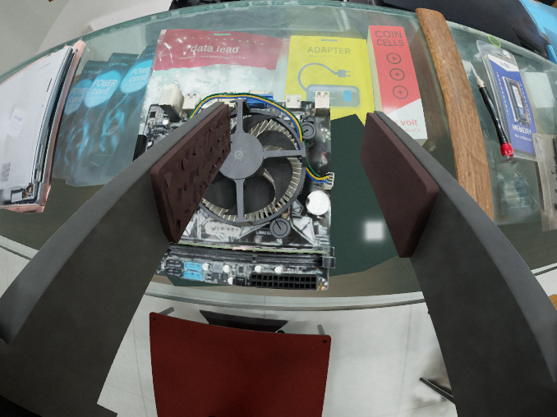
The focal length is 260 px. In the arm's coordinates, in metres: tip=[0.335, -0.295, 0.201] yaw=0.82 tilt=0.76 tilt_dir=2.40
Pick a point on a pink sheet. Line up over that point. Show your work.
Pink sheet: at (80, 45)
Spot straight below the gripper: (294, 192)
Error right in the picture ≈ -0.343 m
Error up in the picture ≈ 0.205 m
Picture right, in the arm's axes = (cos(yaw), sin(yaw)) = (cos(0.82), sin(0.82)) = (0.682, 0.731)
Picture up, in the arm's axes = (-sin(yaw), cos(yaw)) = (-0.731, 0.682)
Move = error right × picture right + error up × picture up = -0.343 × (0.682, 0.731) + 0.205 × (-0.731, 0.682) = (-0.384, -0.111) m
Goal = tip + move = (0.335, -0.295) + (-0.384, -0.111) = (-0.049, -0.406) m
Length of the move = √((-0.384)² + (-0.111)²) = 0.400 m
Already lined up (within 0.02 m)? 0.400 ≥ 0.02, so no
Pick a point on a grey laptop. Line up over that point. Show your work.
Grey laptop: at (1, 181)
Spot straight below the gripper: (294, 192)
Error right in the picture ≈ -0.390 m
Error up in the picture ≈ -0.023 m (measured in the arm's xy plane; from this camera angle, the point appears above the landing spot)
Picture right, in the arm's axes = (cos(yaw), sin(yaw)) = (cos(0.82), sin(0.82)) = (0.682, 0.731)
Picture up, in the arm's axes = (-sin(yaw), cos(yaw)) = (-0.731, 0.682)
Move = error right × picture right + error up × picture up = -0.390 × (0.682, 0.731) + (-0.023) × (-0.731, 0.682) = (-0.249, -0.301) m
Goal = tip + move = (0.335, -0.295) + (-0.249, -0.301) = (0.086, -0.596) m
Length of the move = √((-0.249)² + (-0.301)²) = 0.391 m
Already lined up (within 0.02 m)? 0.391 ≥ 0.02, so no
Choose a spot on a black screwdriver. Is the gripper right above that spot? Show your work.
Black screwdriver: at (502, 136)
Spot straight below the gripper: (294, 192)
Error right in the picture ≈ 0.230 m
Error up in the picture ≈ 0.074 m
Picture right, in the arm's axes = (cos(yaw), sin(yaw)) = (cos(0.82), sin(0.82)) = (0.682, 0.731)
Picture up, in the arm's axes = (-sin(yaw), cos(yaw)) = (-0.731, 0.682)
Move = error right × picture right + error up × picture up = 0.230 × (0.682, 0.731) + 0.074 × (-0.731, 0.682) = (0.103, 0.219) m
Goal = tip + move = (0.335, -0.295) + (0.103, 0.219) = (0.438, -0.076) m
Length of the move = √(0.103² + 0.219²) = 0.242 m
Lined up (within 0.02 m)? 0.242 ≥ 0.02, so no
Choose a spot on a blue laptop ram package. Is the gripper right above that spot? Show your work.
Blue laptop ram package: at (507, 103)
Spot straight below the gripper: (294, 192)
Error right in the picture ≈ 0.268 m
Error up in the picture ≈ 0.129 m
Picture right, in the arm's axes = (cos(yaw), sin(yaw)) = (cos(0.82), sin(0.82)) = (0.682, 0.731)
Picture up, in the arm's axes = (-sin(yaw), cos(yaw)) = (-0.731, 0.682)
Move = error right × picture right + error up × picture up = 0.268 × (0.682, 0.731) + 0.129 × (-0.731, 0.682) = (0.088, 0.284) m
Goal = tip + move = (0.335, -0.295) + (0.088, 0.284) = (0.423, -0.011) m
Length of the move = √(0.088² + 0.284²) = 0.297 m
Lined up (within 0.02 m)? 0.297 ≥ 0.02, so no
